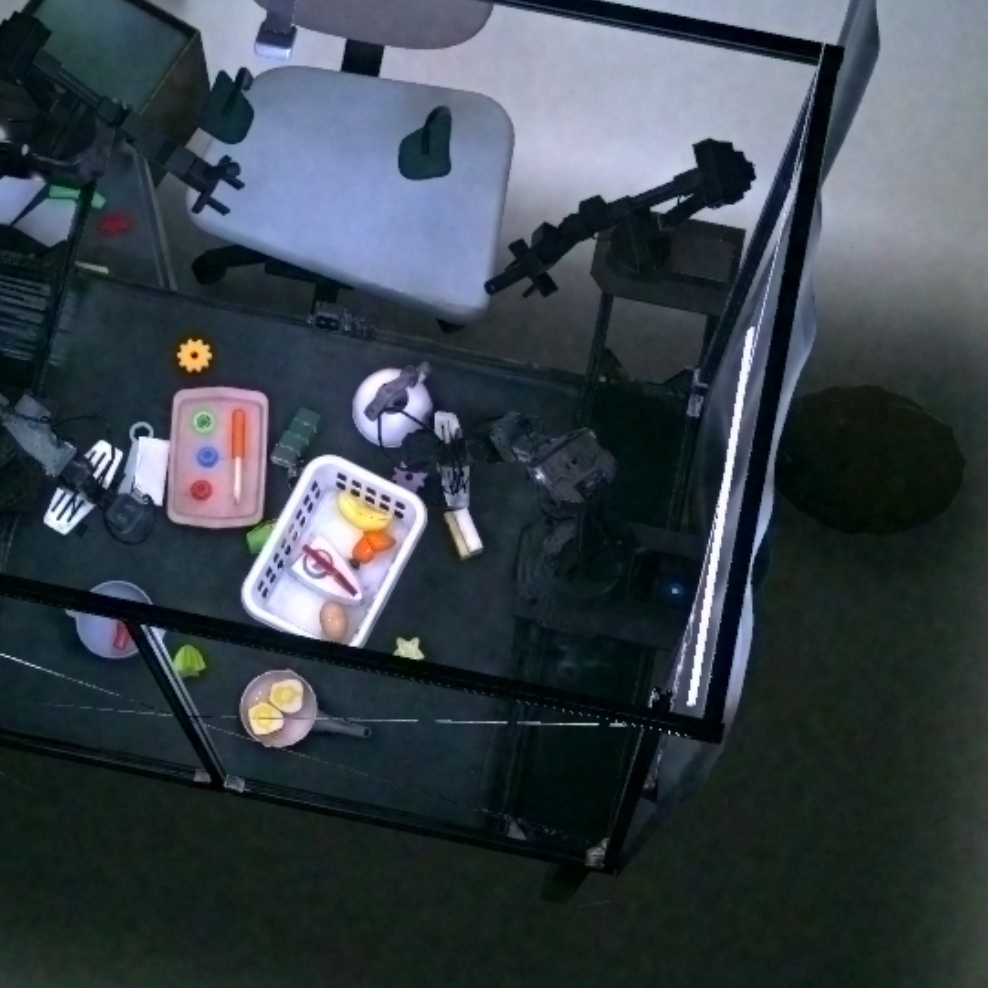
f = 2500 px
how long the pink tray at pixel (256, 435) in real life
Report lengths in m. I'd say 0.23 m.
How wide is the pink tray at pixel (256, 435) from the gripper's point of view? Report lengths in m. Roughly 0.15 m.
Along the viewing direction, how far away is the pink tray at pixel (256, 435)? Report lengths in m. Roughly 3.93 m.
